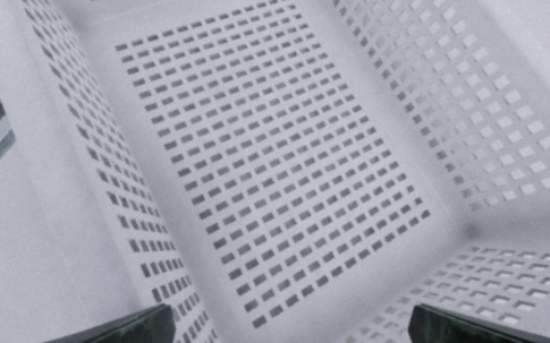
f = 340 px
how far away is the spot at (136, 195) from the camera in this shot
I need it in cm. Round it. 19cm
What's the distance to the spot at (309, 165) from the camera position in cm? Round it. 26cm
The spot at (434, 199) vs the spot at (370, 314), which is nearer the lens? the spot at (370, 314)
